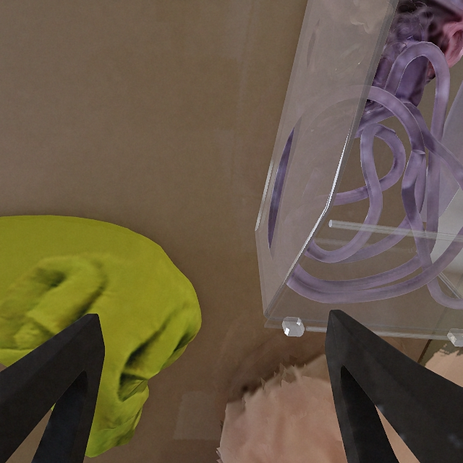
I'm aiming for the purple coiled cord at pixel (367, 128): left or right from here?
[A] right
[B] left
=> [A]
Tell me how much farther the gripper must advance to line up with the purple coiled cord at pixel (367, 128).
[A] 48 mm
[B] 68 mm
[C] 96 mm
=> [C]
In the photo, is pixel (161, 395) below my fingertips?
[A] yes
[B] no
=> [A]
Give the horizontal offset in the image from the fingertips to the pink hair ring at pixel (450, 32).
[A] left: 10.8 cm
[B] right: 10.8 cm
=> [B]
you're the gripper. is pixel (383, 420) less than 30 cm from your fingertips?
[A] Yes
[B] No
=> [A]
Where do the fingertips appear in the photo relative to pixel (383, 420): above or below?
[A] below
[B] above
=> [B]
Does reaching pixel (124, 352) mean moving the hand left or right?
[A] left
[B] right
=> [A]
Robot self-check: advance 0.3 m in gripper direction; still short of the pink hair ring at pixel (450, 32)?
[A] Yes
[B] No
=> [B]
